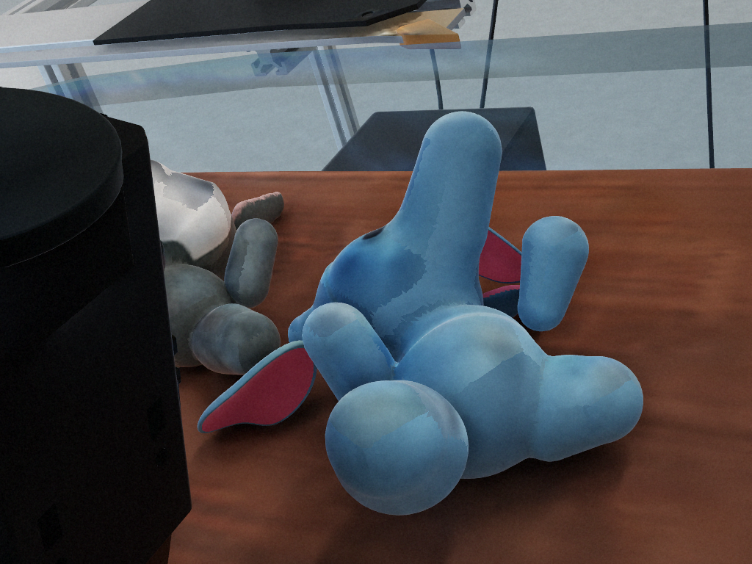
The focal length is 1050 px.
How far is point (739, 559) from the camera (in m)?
0.171
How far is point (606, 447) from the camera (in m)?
0.199
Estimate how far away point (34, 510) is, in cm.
9.2
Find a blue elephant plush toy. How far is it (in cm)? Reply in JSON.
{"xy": [417, 330], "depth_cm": 20.2}
